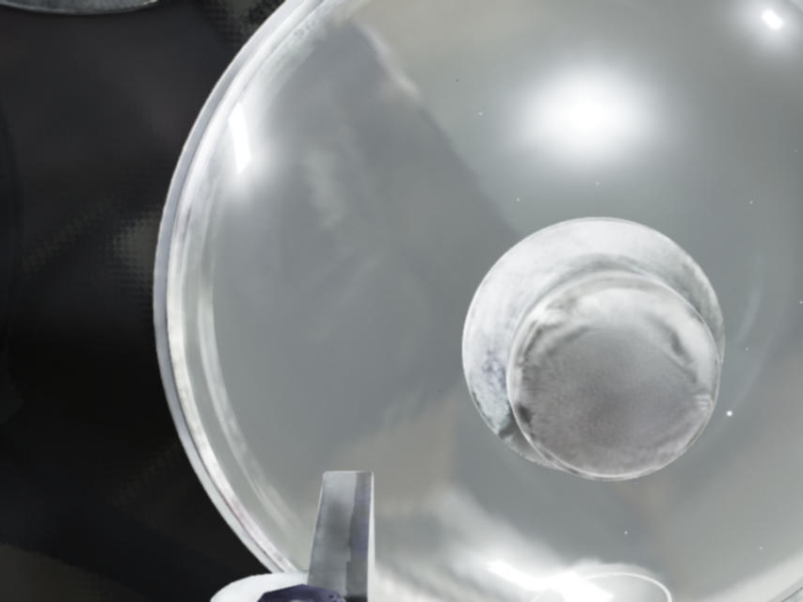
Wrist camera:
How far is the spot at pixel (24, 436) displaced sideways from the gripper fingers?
15.2cm to the left
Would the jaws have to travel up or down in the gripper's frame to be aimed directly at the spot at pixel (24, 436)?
Down
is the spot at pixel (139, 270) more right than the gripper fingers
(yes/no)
No
